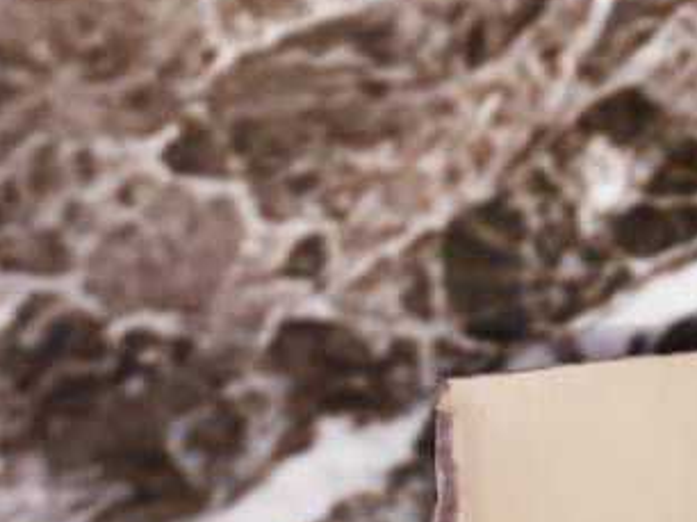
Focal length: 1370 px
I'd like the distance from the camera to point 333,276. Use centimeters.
Looks like 12.6 centimeters.
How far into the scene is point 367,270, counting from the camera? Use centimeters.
Roughly 12.6 centimeters from the viewpoint.
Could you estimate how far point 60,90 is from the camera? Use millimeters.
It's about 121 millimeters away.
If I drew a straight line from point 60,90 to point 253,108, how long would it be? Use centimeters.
Best guess: 1.7 centimeters.
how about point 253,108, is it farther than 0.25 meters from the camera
no
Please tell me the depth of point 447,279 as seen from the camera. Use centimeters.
Roughly 12.8 centimeters from the viewpoint.
